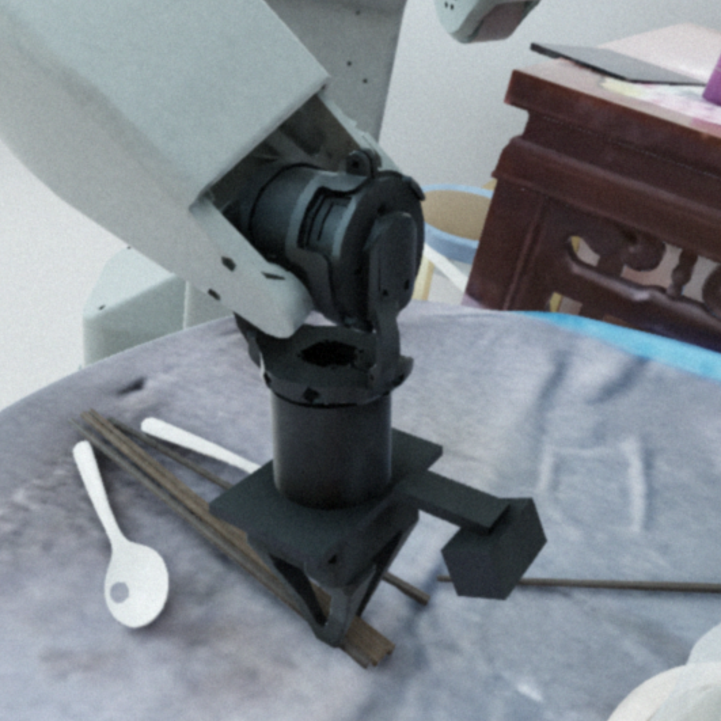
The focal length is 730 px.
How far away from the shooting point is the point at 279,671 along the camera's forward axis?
1.270ft

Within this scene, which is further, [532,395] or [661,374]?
[661,374]

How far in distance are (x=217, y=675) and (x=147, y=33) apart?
11.81 inches

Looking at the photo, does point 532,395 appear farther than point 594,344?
No

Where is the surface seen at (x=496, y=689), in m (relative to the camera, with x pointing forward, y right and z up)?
(0.398, 0.073, -0.175)

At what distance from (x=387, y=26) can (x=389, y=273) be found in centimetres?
44.2

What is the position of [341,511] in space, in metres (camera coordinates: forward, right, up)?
(0.339, -0.008, -0.068)

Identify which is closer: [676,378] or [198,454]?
[198,454]

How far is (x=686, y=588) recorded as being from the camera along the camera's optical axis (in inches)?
18.51

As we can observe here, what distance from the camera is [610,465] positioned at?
22.32 inches

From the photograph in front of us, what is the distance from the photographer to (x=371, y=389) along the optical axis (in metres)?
0.30

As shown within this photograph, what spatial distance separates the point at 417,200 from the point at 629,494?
34.1cm

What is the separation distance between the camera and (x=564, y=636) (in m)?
0.43

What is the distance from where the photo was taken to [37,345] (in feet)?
4.96

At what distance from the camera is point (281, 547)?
324 millimetres

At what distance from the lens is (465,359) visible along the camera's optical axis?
0.65m

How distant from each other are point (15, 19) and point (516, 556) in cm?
27.4
